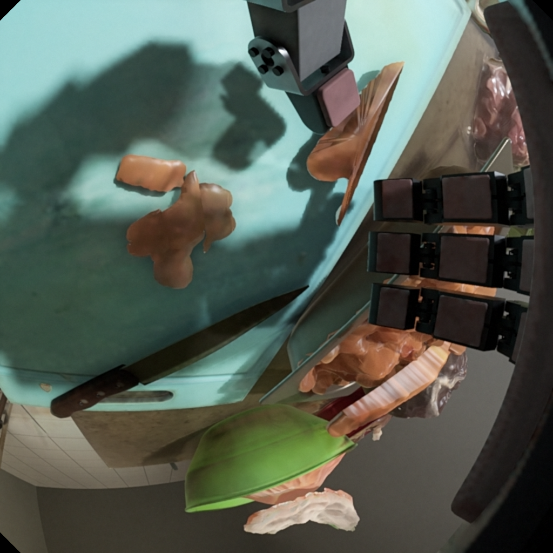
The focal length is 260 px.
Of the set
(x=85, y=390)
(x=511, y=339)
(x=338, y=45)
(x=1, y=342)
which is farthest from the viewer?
(x=85, y=390)

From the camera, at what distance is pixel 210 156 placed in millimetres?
123

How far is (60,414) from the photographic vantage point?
6.93 inches

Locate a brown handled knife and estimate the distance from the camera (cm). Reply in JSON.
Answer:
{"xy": [227, 334], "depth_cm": 20.5}

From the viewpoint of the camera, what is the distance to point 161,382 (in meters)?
0.23

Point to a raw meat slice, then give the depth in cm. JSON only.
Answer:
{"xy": [326, 157], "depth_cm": 13.6}

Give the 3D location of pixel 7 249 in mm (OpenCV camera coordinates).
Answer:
(-158, -16, 93)

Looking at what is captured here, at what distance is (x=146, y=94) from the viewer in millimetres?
89

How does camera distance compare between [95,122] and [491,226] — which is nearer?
[95,122]

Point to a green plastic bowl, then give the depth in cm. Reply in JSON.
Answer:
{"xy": [281, 454], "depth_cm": 27.6}

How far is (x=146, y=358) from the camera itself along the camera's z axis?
0.19 metres

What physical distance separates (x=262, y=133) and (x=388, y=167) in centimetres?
10.5

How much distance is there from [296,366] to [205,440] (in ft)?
0.81

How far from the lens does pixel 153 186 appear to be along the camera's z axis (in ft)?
0.37

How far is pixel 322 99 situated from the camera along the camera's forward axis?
81 mm

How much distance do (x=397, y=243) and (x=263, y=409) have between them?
1.133 feet

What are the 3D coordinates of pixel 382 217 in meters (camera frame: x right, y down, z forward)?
(0.065, -0.036, 0.148)

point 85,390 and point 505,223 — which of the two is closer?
point 505,223

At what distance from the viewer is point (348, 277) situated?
0.23 m

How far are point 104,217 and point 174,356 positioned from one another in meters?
0.13
